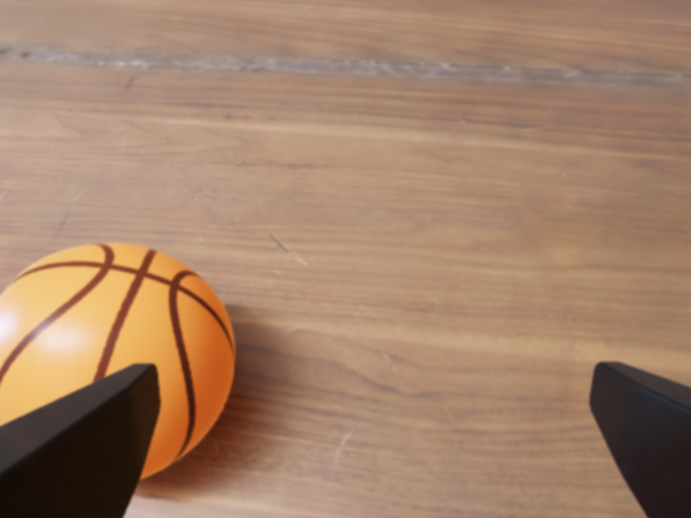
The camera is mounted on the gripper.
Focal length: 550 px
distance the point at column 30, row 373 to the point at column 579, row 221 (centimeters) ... 34.9
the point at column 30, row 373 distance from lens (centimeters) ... 21.6
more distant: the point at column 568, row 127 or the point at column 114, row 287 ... point at column 568, row 127
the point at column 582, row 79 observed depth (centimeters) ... 48.1
